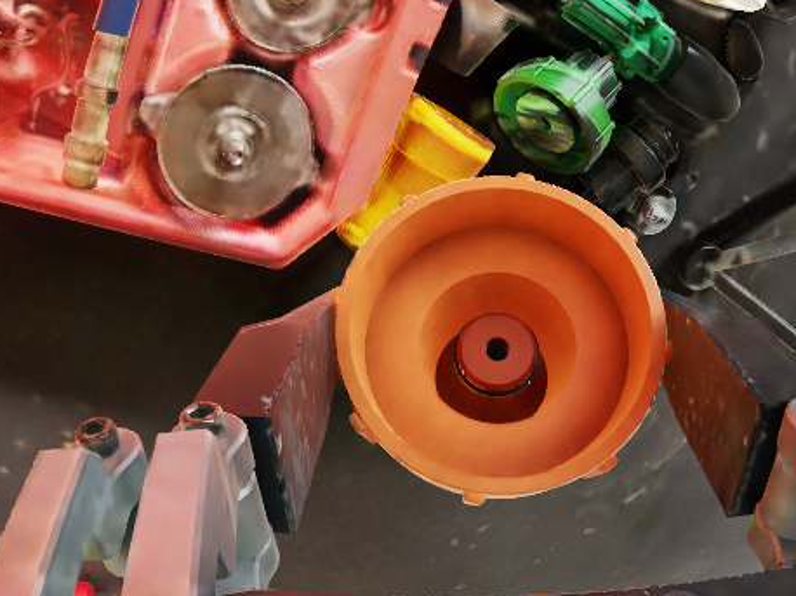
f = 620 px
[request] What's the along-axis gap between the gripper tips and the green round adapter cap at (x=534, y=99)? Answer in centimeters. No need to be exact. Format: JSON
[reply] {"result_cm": 17}
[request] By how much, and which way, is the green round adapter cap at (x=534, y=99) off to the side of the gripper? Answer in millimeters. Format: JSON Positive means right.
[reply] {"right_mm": 30}
